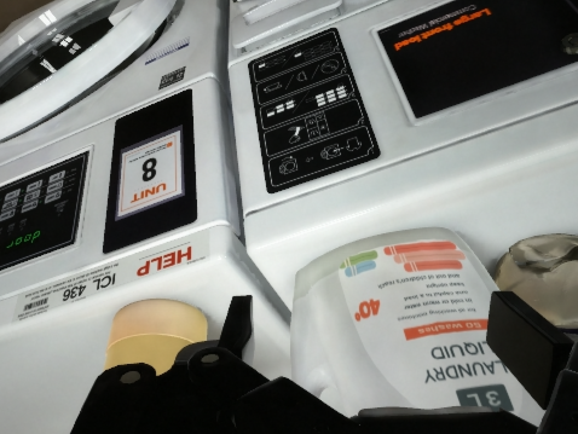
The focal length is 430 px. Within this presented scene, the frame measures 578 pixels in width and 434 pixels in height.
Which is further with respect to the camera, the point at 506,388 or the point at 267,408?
the point at 506,388

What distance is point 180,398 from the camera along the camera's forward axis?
10.4 centimetres

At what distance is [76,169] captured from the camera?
521 mm

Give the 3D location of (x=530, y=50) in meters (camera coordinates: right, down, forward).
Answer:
(0.211, -0.146, 0.376)

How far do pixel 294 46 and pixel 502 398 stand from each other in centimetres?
39.8

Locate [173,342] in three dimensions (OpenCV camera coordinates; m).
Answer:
(-0.105, 0.115, 0.396)

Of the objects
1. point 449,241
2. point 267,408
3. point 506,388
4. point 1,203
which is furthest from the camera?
point 1,203

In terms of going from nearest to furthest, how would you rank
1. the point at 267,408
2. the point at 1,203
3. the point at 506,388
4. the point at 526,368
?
the point at 267,408
the point at 526,368
the point at 506,388
the point at 1,203

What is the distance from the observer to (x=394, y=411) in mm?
95

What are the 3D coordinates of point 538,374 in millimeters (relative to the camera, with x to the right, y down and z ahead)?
(74, 46, 126)

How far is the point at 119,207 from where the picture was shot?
1.511 ft

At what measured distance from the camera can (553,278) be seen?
402mm

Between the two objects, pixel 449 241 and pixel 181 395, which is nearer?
pixel 181 395

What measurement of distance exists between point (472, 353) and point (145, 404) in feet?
0.842

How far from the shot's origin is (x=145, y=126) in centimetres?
51.6

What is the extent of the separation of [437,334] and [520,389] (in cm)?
6.0

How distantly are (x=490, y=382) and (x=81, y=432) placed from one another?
0.269 m

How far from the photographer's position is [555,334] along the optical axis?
0.124 m

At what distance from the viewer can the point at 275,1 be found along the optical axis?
0.561m

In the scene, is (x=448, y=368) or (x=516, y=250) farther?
(x=516, y=250)

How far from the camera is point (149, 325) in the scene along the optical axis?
0.399 meters

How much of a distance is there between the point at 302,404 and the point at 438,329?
0.817 ft
